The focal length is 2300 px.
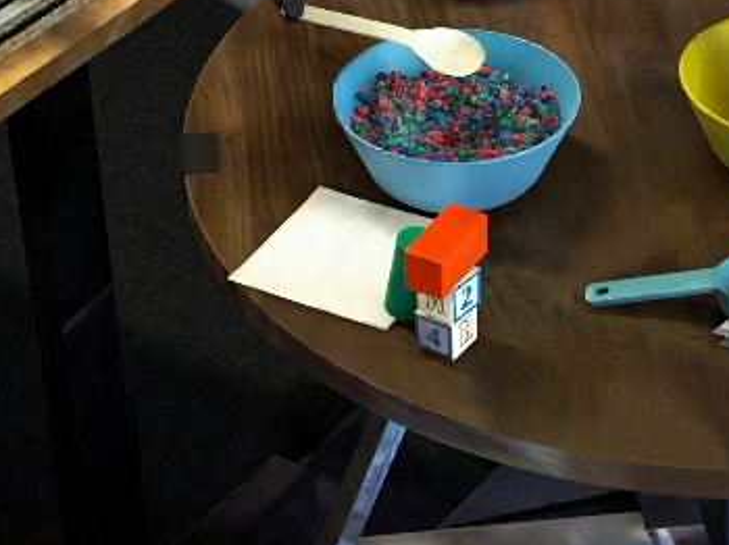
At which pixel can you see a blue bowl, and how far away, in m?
[425,175], 1.570 m

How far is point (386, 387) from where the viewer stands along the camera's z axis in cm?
147.2

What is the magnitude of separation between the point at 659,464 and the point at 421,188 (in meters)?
0.288

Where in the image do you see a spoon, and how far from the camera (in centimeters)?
(459, 63), 161.5 centimeters

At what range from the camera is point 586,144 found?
1685 mm

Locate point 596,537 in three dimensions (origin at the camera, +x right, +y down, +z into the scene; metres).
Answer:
(0.197, 0.225, 1.956)

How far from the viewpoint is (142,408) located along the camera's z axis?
3072mm

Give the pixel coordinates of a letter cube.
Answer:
(446, 344)

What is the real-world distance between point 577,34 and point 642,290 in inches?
13.70

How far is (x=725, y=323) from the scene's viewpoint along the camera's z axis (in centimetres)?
149.5

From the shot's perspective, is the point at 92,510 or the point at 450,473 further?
the point at 450,473

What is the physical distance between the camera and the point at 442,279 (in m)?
1.436

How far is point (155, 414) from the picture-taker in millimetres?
3061

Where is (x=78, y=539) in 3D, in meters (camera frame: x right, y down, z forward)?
(-0.308, 0.288, 2.479)

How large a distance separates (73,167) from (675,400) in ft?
3.020

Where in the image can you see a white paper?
(325, 263)

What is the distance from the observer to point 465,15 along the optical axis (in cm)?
183.4

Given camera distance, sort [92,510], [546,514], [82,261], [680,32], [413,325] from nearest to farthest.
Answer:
[413,325] → [680,32] → [546,514] → [82,261] → [92,510]

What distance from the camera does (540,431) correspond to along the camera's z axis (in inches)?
56.48

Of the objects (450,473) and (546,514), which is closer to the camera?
(546,514)

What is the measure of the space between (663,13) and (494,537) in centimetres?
46.9
